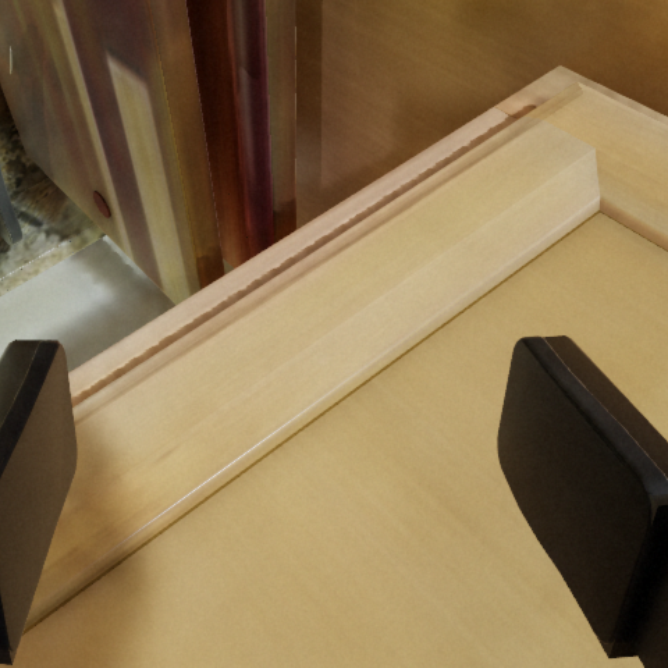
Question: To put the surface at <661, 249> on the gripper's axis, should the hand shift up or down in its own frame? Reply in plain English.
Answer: To aim directly at the surface at <661, 249>, the end effector must shift, in its own frame, down.

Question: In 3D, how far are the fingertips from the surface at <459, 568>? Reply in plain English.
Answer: The distance separating the surface at <459, 568> from the fingertips is 15 cm.

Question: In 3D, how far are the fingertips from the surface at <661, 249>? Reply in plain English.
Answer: The distance separating the surface at <661, 249> from the fingertips is 25 cm.

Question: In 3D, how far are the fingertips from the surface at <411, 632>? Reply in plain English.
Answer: The distance separating the surface at <411, 632> from the fingertips is 14 cm.

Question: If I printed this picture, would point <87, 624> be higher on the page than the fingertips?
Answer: No.

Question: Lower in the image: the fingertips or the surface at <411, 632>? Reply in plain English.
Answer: In the image, the surface at <411, 632> appears lower than the fingertips.

